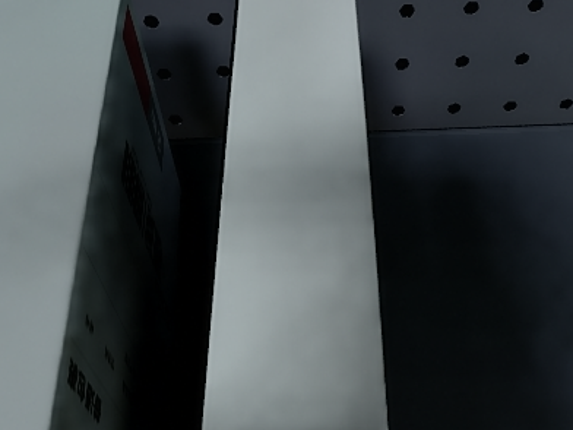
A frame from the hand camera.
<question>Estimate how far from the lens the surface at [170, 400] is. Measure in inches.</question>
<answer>The surface at [170, 400] sits about 9 inches away.</answer>
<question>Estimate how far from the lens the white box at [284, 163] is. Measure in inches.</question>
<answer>The white box at [284, 163] sits about 6 inches away.</answer>
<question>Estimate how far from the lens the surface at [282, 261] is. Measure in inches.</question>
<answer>The surface at [282, 261] sits about 5 inches away.</answer>
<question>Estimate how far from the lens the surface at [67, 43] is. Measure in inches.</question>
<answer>The surface at [67, 43] sits about 7 inches away.</answer>
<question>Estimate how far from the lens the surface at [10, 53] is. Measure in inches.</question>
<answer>The surface at [10, 53] sits about 7 inches away.</answer>
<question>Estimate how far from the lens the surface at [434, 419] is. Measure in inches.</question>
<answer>The surface at [434, 419] sits about 8 inches away.</answer>
